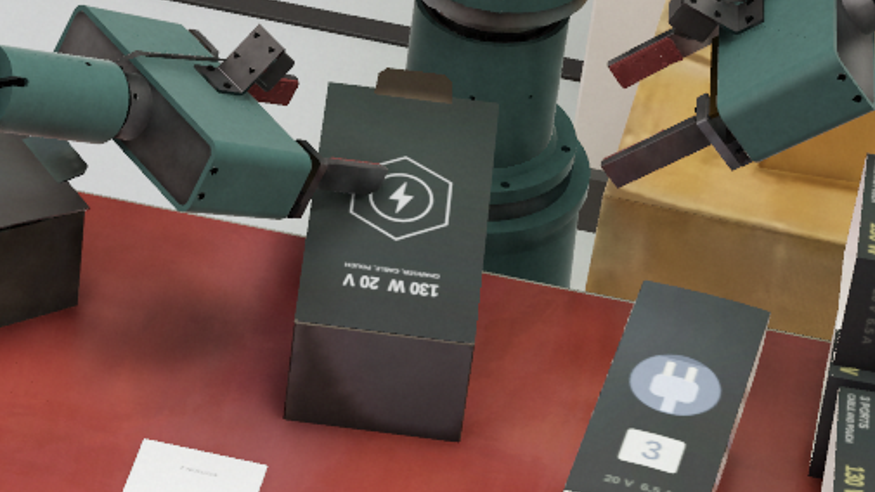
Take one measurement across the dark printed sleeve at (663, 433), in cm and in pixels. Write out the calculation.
Actual size ~ 7.4 cm
Endpoints: (594, 410), (727, 454)
Size in the image = sqrt((727 - 594)**2 + (454 - 410)**2) = 140 px
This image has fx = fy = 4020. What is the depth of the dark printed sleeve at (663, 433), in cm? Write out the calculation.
Distance = focal length * actual size / size in the image = 4020 * 7.4 / 140 = 212.5 cm
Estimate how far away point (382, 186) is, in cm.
229.3
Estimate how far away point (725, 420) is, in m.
2.142
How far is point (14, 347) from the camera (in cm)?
229.9
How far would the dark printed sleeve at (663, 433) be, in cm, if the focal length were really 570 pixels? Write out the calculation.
Distance = focal length * actual size / size in the image = 570 * 7.4 / 140 = 30.1 cm
